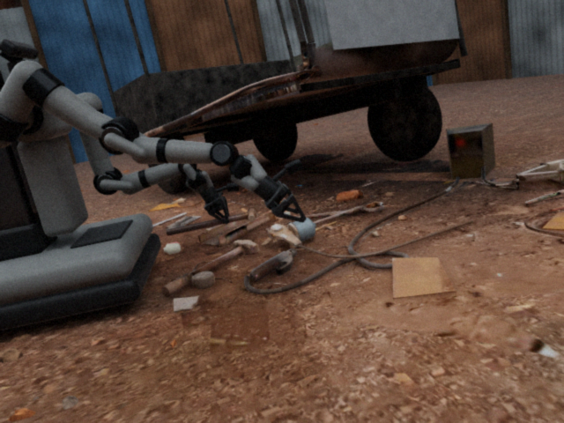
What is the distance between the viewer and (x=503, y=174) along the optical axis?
6.808 ft

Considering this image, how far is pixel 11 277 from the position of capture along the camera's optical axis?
4.349 feet

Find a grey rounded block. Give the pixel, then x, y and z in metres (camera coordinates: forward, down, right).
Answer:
(199, 278), at (1.476, 0.198, -0.246)

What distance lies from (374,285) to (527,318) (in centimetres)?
37.8

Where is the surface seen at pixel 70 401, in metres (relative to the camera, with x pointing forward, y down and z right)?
(1.008, 0.387, -0.432)

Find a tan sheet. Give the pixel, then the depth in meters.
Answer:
(405,271), 1.301 meters

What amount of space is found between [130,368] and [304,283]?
1.640 ft

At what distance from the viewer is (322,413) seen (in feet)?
2.760

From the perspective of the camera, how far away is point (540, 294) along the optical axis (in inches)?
42.73

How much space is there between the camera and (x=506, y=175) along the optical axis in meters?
2.055

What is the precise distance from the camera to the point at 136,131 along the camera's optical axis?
4.251ft

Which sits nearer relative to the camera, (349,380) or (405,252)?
(349,380)

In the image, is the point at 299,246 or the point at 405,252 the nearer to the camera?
the point at 405,252

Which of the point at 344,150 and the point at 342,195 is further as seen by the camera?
the point at 344,150

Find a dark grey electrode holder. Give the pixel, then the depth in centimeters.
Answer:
[270, 266], 147.8 centimeters

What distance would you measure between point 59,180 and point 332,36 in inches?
42.39

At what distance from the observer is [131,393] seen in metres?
1.008

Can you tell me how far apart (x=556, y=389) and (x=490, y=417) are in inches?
5.05

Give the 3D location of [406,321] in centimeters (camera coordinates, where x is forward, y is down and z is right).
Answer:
(108.2, 24.0, 27.3)

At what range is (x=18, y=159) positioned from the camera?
1.413 meters
